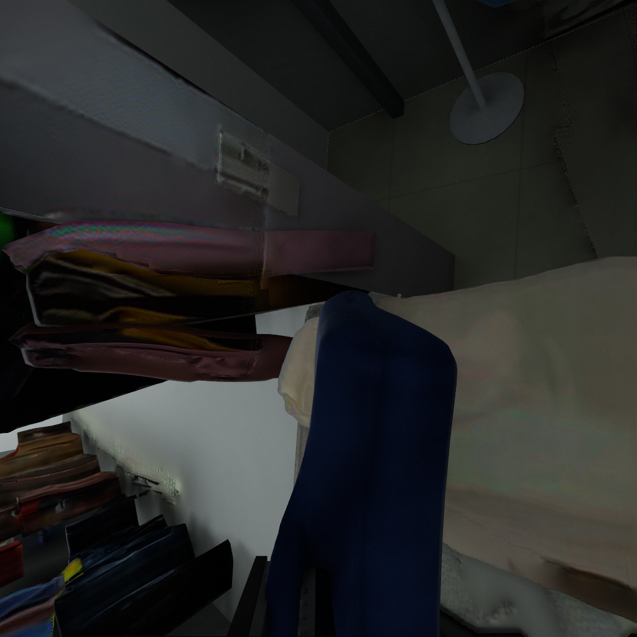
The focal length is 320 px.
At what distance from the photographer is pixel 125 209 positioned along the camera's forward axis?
422mm

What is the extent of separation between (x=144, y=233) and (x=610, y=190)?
1.515m

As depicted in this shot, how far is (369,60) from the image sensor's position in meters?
1.413

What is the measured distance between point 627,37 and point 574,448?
5.627 feet

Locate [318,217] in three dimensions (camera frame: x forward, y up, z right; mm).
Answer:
(723, 227, -1)

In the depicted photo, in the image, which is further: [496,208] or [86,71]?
[496,208]

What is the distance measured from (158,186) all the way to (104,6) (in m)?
1.167

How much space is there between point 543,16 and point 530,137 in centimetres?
40.2

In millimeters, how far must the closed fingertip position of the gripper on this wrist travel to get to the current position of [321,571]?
13

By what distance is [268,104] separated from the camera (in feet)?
5.356

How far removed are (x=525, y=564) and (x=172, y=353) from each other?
0.469 m

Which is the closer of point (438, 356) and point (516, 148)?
point (438, 356)

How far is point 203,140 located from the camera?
1.651 ft

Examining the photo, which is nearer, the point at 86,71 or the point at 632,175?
the point at 86,71

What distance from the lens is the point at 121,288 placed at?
0.439m

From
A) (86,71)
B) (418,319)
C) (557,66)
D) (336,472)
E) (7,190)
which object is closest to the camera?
(336,472)

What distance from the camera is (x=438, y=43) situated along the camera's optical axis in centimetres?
134.3

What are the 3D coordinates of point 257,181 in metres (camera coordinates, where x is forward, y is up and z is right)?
(0.578, 0.246, -0.109)

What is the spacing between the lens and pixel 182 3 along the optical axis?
1.237 m

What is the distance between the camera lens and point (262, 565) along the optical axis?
9.7 centimetres

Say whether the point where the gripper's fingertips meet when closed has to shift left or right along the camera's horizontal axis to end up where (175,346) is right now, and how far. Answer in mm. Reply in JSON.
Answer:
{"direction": "left", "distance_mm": 203}

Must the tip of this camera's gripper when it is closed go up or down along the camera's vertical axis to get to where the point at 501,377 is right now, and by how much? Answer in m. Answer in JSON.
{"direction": "up", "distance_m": 0.037}

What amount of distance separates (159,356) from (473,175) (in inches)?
59.95

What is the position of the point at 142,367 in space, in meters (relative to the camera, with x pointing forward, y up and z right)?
(0.507, -0.078, -0.277)

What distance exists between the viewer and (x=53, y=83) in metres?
0.361

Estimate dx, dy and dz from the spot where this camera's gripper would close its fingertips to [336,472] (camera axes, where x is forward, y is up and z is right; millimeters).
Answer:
(-3, 34, 14)

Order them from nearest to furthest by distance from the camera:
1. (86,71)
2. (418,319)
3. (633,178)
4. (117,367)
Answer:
(418,319) < (86,71) < (117,367) < (633,178)
